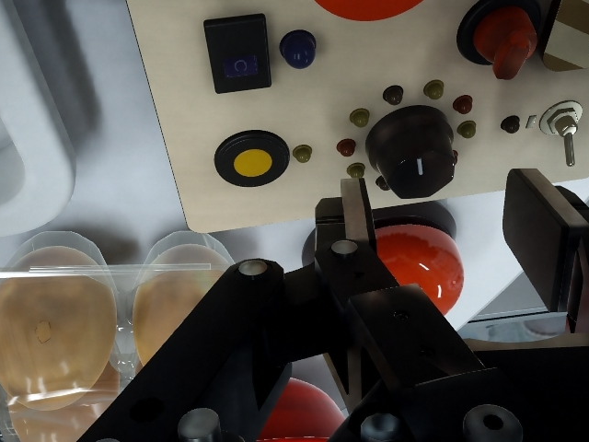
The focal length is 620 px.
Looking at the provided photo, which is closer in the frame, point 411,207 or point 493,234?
point 411,207

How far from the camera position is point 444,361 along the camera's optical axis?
8.5cm

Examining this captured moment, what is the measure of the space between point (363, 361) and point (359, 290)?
1.4 centimetres

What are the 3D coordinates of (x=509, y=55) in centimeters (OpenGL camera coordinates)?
(5.4, 4.1, -15.4)

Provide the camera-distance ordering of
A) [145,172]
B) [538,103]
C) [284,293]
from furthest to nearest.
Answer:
1. [145,172]
2. [538,103]
3. [284,293]

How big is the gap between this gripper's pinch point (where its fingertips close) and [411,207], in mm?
86

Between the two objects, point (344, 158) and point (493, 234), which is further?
point (493, 234)

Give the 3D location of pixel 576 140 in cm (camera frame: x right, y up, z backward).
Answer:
(9.5, 2.7, -20.8)

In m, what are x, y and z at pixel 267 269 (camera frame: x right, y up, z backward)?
(-0.005, -0.009, -0.120)

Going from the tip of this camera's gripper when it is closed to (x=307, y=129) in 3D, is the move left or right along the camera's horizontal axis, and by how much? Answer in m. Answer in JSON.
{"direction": "left", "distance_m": 0.034}

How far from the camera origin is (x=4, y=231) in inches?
7.66

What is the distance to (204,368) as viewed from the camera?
0.097 metres

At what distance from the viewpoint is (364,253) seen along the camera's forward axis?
0.123 metres

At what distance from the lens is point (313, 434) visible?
1.048 feet

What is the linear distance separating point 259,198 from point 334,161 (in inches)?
1.11

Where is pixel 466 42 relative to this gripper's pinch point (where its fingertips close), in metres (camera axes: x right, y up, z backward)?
(0.009, 0.044, 0.003)

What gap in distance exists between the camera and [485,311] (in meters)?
1.217

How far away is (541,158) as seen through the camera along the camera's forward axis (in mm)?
212

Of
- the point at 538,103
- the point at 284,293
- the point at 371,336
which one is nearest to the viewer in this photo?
the point at 371,336

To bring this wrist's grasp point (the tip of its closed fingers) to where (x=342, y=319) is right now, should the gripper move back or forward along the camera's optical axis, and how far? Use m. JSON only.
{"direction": "back", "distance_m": 0.062}

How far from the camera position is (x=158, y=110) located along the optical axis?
6.74 inches

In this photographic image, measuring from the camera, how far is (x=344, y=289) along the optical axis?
0.367 ft

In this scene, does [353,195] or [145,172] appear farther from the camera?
[145,172]

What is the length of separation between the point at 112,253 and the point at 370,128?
129 millimetres

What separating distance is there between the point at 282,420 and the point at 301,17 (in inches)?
8.91

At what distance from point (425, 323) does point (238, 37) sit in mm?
93
